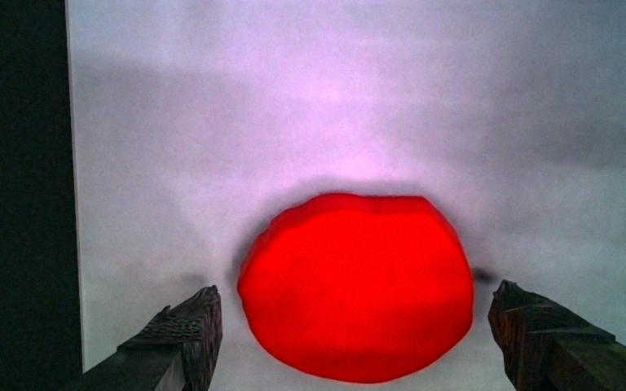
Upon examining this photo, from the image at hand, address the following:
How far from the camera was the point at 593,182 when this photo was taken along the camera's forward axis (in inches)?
5.35

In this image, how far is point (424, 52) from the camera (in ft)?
0.394

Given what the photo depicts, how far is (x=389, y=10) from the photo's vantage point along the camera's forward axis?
0.379 ft

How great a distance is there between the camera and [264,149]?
13.3 centimetres

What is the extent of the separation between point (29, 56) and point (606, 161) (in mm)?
124

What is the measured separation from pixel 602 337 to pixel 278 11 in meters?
0.087

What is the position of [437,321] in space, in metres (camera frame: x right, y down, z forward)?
(0.030, 0.030, 0.147)

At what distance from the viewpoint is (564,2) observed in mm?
114

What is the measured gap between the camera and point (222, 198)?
0.140m

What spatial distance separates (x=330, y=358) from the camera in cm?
15.4

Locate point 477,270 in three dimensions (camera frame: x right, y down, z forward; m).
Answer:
(0.040, 0.018, 0.150)

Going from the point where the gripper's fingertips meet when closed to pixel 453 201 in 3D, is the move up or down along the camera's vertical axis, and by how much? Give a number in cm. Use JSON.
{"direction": "up", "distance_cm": 2.2}

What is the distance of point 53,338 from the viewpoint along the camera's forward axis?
0.171 meters

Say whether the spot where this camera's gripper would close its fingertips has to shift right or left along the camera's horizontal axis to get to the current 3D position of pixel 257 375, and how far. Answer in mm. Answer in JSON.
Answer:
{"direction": "left", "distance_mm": 26}

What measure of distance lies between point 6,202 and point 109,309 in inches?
1.46

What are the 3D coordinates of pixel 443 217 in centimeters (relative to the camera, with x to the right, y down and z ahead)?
(3.0, 0.5, 13.8)

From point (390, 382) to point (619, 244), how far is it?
7.2 centimetres

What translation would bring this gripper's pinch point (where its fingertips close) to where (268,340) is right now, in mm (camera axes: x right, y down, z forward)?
(-21, 13, 7)

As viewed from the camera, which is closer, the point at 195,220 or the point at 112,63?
the point at 112,63

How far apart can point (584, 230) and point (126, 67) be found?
0.109m

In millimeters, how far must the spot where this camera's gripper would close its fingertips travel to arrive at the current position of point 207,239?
38

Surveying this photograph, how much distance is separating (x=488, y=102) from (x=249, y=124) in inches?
1.97

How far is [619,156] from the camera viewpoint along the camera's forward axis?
132 mm

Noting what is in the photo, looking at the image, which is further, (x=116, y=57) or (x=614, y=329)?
(x=614, y=329)
